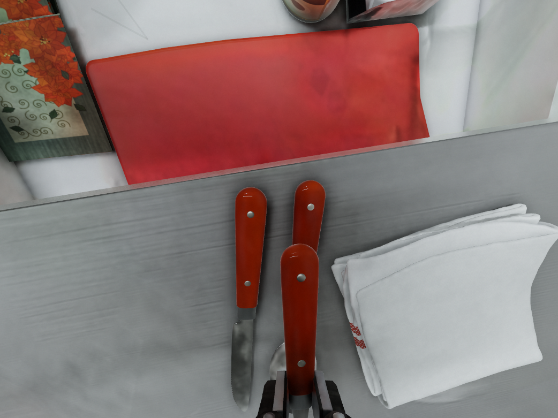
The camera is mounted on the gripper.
the white folded towel at (418, 346) height off gripper centerline, wrist view: 9 mm up.
the white folded towel at (418, 346) lateral position vs fingertips: 94 mm to the right.
